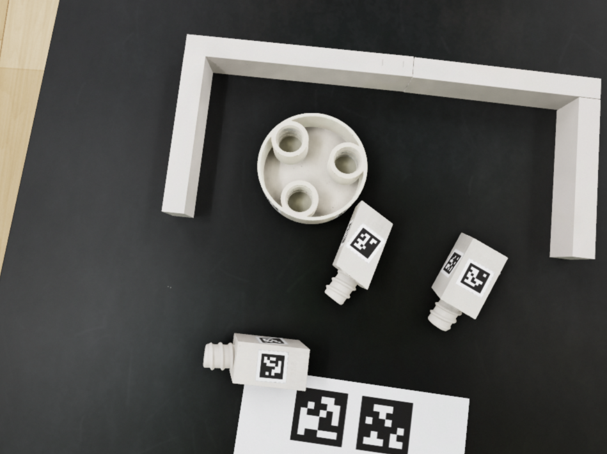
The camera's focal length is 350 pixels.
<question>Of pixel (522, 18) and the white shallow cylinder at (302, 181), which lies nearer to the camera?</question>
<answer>The white shallow cylinder at (302, 181).</answer>
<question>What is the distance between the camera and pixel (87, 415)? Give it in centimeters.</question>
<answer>32.1 centimeters.</answer>
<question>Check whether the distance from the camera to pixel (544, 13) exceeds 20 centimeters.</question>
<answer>Yes.</answer>
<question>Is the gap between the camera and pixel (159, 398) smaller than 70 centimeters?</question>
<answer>Yes.</answer>
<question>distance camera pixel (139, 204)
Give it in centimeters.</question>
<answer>34.2 centimeters.</answer>
